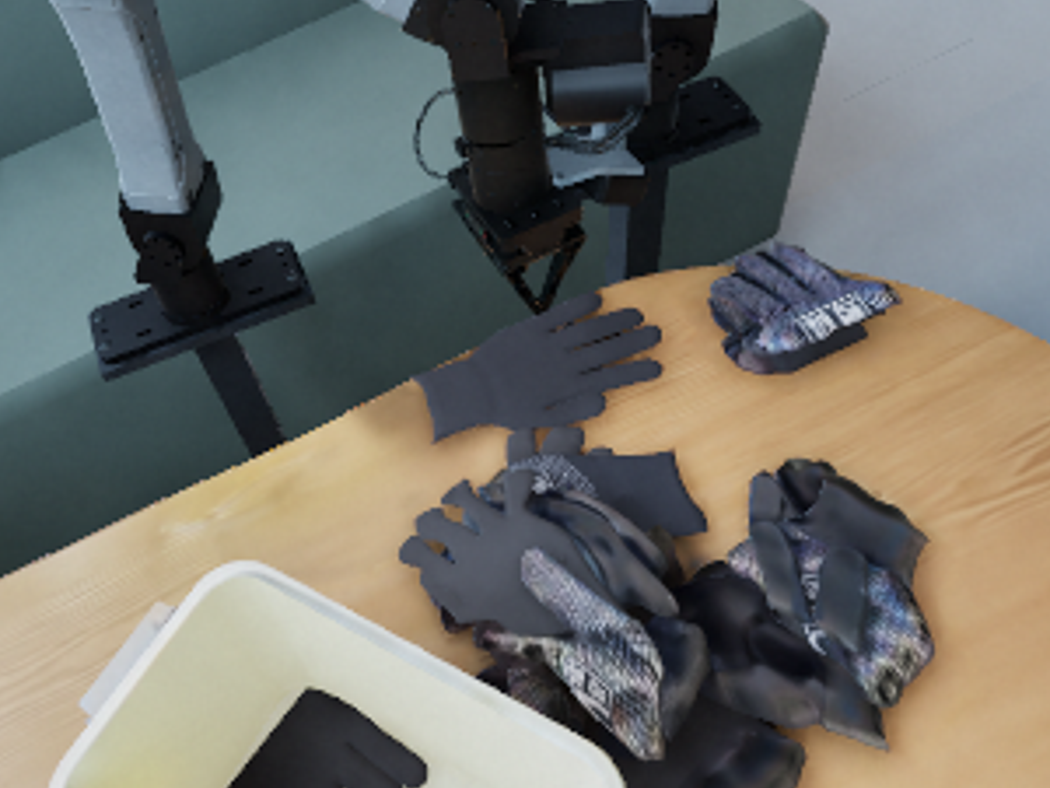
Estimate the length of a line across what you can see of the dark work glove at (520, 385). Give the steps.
Real size ≈ 20.6 cm
Endpoints: (434, 424), (656, 325)
Size in the image = sqrt((656 - 434)^2 + (424 - 325)^2) = 243 px
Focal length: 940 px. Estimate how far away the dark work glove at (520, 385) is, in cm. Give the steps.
Distance = focal length * real size / size in the image = 940 * 20.6 / 243 = 79.7 cm
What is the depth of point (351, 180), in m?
1.214
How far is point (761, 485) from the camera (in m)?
0.693
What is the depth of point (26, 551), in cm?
130.4
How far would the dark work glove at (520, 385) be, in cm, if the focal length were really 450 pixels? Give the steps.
Distance = focal length * real size / size in the image = 450 * 20.6 / 243 = 38.1 cm
